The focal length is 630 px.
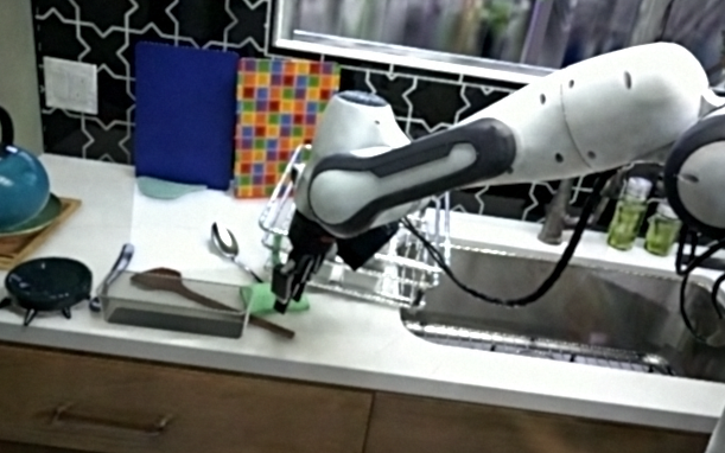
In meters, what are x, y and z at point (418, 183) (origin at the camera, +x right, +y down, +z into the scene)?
(0.058, -0.045, 0.664)

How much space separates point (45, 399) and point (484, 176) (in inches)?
31.88

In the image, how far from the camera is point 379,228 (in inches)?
35.58

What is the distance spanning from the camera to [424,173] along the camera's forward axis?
2.159 ft

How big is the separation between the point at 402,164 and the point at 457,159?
60 millimetres

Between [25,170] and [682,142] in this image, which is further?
[25,170]

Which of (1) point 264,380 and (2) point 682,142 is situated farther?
(1) point 264,380

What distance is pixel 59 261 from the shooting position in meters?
1.05

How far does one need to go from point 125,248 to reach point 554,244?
0.93 meters

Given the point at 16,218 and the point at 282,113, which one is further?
the point at 282,113

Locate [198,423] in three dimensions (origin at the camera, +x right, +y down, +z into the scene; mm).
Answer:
(-268, 323, 1033)

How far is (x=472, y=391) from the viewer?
3.237 ft

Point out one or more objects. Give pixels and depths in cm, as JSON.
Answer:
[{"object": "blue cutting board", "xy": [171, 147], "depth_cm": 143.5}, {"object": "green bottle", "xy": [625, 216], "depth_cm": 146.1}, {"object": "brown spatula", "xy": [258, 320], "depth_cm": 102.6}, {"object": "clear rectangular container", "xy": [127, 293], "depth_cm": 102.0}, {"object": "dark round disc", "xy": [49, 294], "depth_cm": 98.1}]

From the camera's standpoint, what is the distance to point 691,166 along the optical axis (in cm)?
49.9

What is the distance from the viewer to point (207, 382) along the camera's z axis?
1.00 m

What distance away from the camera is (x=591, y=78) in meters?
0.59

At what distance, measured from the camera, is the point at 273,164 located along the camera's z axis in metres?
1.44

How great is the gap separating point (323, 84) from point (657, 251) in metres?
0.87
